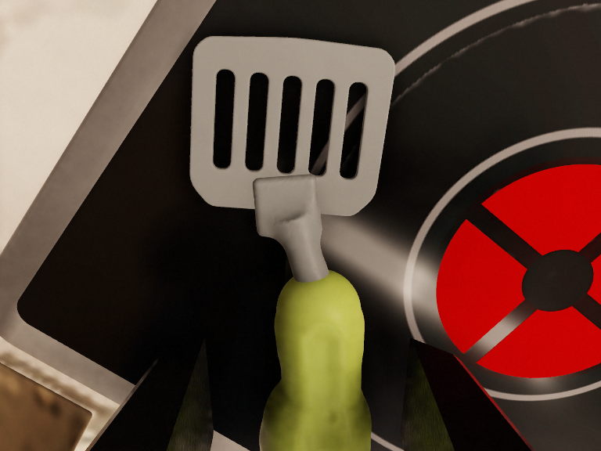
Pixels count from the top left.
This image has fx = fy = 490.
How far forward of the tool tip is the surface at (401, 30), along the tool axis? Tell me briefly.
Around 7 millimetres to go.

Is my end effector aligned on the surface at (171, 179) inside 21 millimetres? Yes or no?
no

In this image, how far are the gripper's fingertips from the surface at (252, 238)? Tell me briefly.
Approximately 33 millimetres.

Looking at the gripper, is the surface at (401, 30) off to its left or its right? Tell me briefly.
Right, that's it.

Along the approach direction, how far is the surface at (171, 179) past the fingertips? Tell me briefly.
Estimated 7 millimetres.

